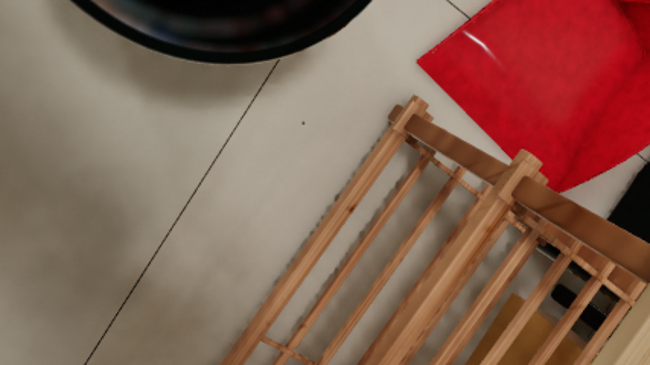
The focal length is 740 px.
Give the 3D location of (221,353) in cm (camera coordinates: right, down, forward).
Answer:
(-11.8, 19.9, 88.1)

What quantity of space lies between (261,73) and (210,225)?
0.175 m

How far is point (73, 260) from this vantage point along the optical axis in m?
0.804

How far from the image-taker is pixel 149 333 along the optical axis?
85.0 cm

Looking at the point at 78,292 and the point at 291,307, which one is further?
the point at 291,307

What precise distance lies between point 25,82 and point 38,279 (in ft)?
0.658

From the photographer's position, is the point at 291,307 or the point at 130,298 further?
the point at 291,307

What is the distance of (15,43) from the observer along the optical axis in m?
0.731

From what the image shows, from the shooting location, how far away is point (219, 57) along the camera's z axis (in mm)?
506

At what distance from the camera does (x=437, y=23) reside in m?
0.839

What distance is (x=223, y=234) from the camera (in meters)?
0.841

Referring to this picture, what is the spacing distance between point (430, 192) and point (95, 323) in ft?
1.319

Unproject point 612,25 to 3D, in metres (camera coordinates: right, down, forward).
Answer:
(0.362, -0.199, 0.901)

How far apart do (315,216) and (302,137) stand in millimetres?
96

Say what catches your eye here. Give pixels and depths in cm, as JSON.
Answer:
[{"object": "red dustpan", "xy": [589, 41], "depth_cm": 89.8}]

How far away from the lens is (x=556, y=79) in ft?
2.953

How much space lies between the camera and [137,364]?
0.856m
